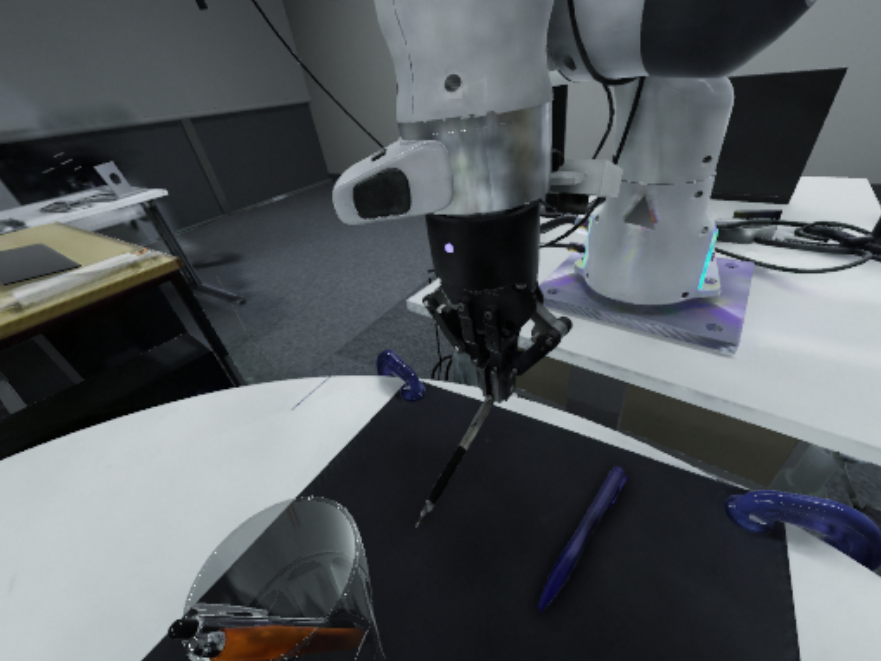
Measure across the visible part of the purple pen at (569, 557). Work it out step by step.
True size ≈ 13.0 cm
Edge pixels: (538, 610), (622, 469)
Size in pixels = √((622 − 538)² + (610 − 469)²) = 164 px
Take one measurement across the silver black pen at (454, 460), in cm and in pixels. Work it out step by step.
True size ≈ 11.9 cm
Edge pixels: (417, 525), (493, 394)
Size in pixels = √((493 − 417)² + (525 − 394)²) = 151 px
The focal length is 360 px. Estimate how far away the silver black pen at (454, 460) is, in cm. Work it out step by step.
Distance from the camera = focal length × true size ÷ size in pixels = 360 × 11.9 ÷ 151 = 28.4 cm
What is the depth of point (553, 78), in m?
0.23
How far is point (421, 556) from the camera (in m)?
0.29
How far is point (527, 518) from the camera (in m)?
0.30
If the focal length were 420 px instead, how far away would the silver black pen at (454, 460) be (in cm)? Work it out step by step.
Distance from the camera = focal length × true size ÷ size in pixels = 420 × 11.9 ÷ 151 = 33.1 cm
